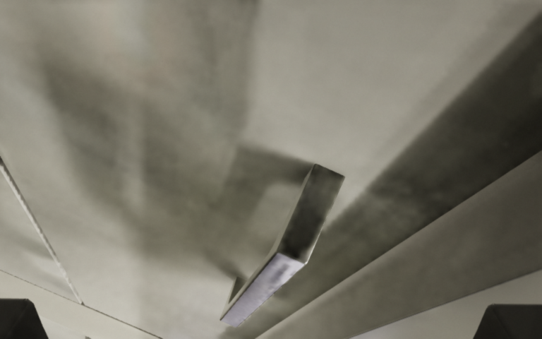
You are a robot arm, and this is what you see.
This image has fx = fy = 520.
What's the distance to the spot at (228, 6) from the camera position (inches)? Answer in JSON. -> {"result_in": 4.9}
Tell me whether the spot at (241, 75) is closer to the camera than the spot at (252, 256). Answer in JSON. -> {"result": true}
How much is the distance from the spot at (348, 191) to the spot at (363, 24) (inches)? Answer in JSON. -> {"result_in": 3.0}
Which is nearer to us in this shot, the spot at (106, 286) or the spot at (348, 191)? Answer in JSON. -> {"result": "spot at (348, 191)"}
